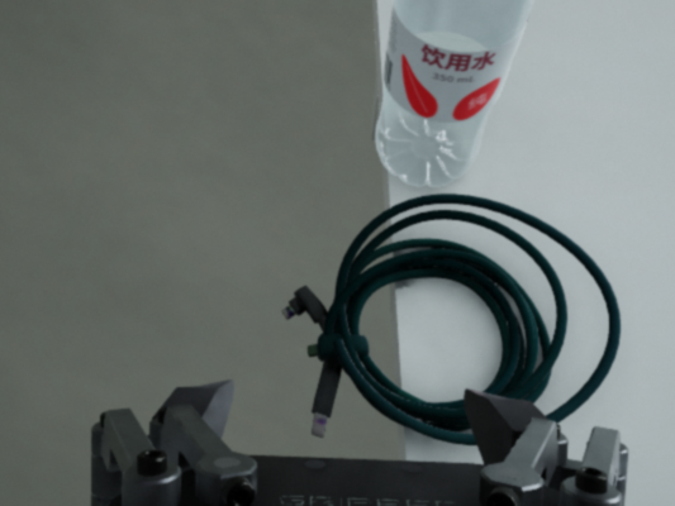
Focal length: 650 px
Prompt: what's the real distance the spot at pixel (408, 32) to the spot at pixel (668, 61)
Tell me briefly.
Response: 224 mm

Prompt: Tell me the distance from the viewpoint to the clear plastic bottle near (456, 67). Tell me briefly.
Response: About 265 mm from the camera.

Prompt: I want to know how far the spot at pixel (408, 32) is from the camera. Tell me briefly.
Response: 263 mm.

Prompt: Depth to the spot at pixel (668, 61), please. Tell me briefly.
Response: It's 401 mm away.

